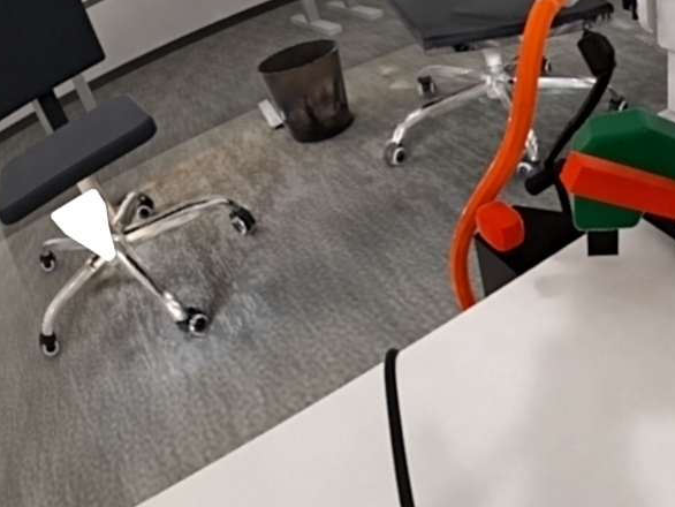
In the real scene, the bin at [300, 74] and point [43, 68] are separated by 0.81 m, point to point.
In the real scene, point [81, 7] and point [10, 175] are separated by 0.53 m, point to point.
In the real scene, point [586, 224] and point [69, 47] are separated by 1.75 m, point to point.
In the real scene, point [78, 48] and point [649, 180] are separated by 1.77 m, point to point.
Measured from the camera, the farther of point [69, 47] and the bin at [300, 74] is the bin at [300, 74].
